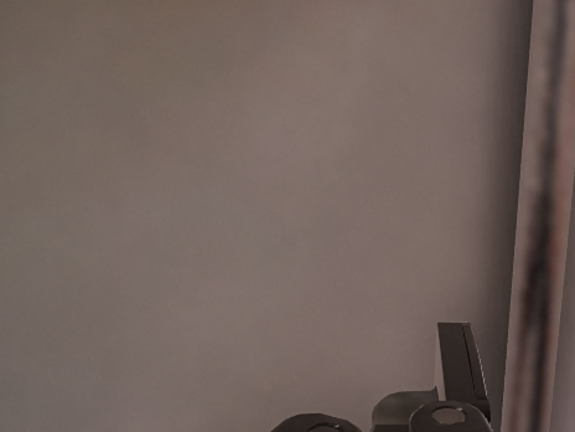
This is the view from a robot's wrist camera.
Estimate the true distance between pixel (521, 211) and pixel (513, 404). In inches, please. My estimate is 1.8in.
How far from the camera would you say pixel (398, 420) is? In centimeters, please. That's 12.9cm.
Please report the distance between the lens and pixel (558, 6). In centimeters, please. That's 15.6cm.
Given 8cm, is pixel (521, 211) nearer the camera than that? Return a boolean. False
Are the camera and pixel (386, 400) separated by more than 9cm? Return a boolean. True
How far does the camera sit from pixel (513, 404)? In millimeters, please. 180mm from the camera.
